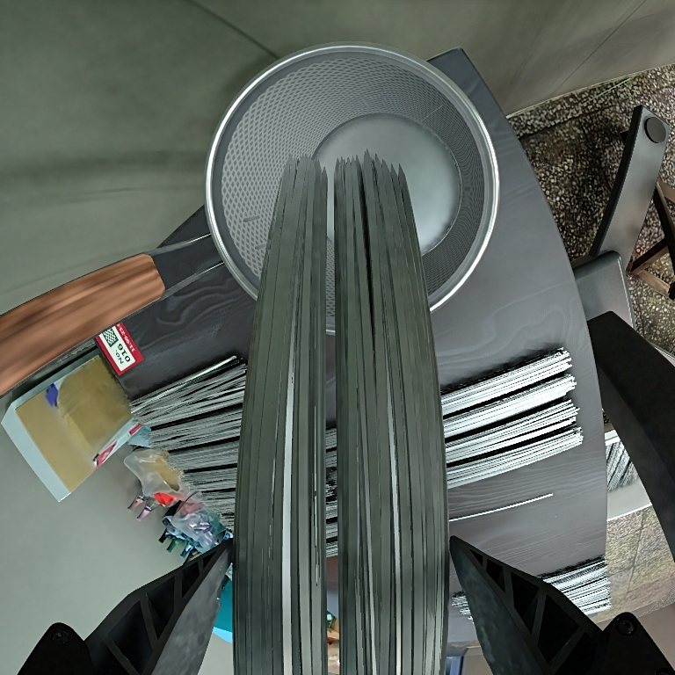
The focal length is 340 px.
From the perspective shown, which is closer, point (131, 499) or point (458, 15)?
point (458, 15)

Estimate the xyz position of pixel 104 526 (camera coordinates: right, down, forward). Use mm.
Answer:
(-1148, 932, 1219)

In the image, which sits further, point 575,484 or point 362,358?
point 575,484

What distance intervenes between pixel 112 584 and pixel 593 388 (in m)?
1.96

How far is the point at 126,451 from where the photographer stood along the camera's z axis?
4.981 feet

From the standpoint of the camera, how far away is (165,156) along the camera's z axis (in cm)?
20.8

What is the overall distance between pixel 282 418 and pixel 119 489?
1857 millimetres

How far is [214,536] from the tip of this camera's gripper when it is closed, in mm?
1513

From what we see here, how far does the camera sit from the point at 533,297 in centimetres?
29.9

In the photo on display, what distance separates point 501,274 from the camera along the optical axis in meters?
0.30

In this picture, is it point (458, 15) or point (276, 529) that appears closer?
point (276, 529)

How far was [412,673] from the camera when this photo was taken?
0.07 metres

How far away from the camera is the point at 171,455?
1.832ft

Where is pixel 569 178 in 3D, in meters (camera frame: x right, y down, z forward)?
(0.542, -0.370, 0.606)

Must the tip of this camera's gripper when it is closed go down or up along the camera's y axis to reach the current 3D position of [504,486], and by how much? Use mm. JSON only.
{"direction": "down", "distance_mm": 136}

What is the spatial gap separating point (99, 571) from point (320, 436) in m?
1.85

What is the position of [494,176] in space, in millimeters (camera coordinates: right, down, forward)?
(71, -73, 131)

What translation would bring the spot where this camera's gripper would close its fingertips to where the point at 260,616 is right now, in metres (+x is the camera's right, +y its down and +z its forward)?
(-0.025, 0.015, -0.020)

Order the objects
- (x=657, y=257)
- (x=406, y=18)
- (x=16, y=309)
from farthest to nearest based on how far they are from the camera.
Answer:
(x=657, y=257), (x=406, y=18), (x=16, y=309)

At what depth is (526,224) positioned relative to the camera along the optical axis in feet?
0.90

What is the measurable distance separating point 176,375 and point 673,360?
42.34 inches

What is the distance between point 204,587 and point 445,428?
0.34 metres

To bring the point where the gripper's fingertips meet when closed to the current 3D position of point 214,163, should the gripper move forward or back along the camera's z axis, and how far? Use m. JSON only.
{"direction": "forward", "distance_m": 0.068}

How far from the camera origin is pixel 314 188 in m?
0.15

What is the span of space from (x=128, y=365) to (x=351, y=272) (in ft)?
1.75

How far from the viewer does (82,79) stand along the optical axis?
9.1 cm

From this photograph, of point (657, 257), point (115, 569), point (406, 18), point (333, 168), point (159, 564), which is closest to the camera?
point (406, 18)
